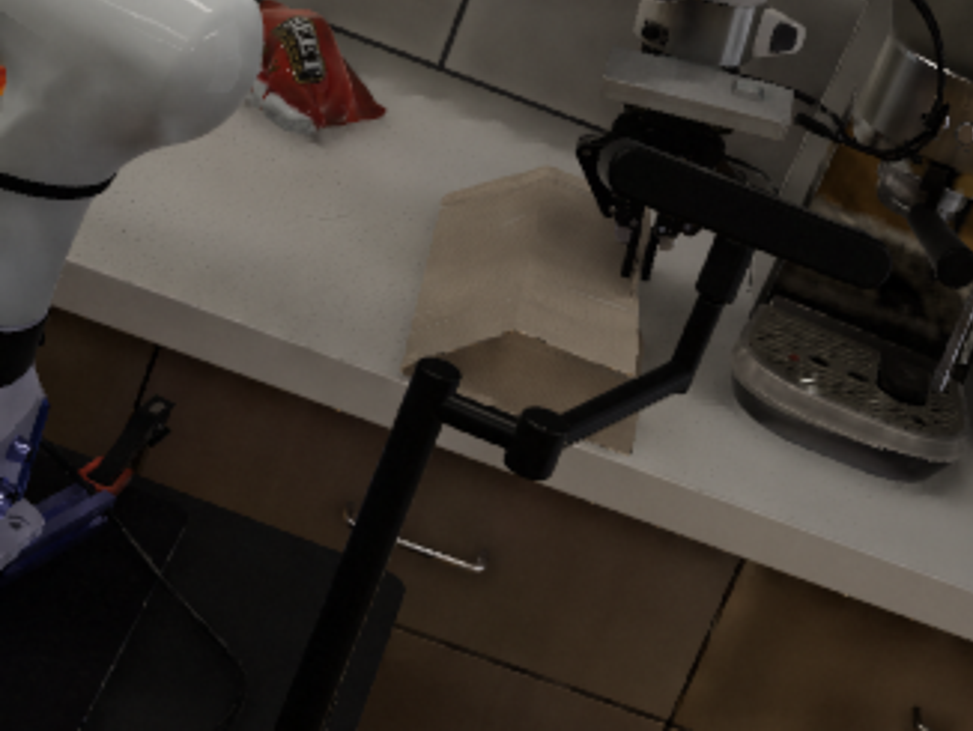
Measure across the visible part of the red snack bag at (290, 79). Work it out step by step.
Actual size ≈ 8.2 cm
Edges: (253, 104), (339, 48)
Size in the image = sqrt((339 - 253)^2 + (104 - 48)^2) = 103 px
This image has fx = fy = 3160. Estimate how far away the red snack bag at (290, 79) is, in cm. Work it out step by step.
Depth = focal length * actual size / size in the image = 3160 * 8.2 / 103 = 251.6 cm
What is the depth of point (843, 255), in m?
1.77
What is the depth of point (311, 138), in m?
2.50
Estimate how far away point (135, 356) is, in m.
2.21
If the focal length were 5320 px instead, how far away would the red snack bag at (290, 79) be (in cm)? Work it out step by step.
Depth = focal length * actual size / size in the image = 5320 * 8.2 / 103 = 423.5 cm
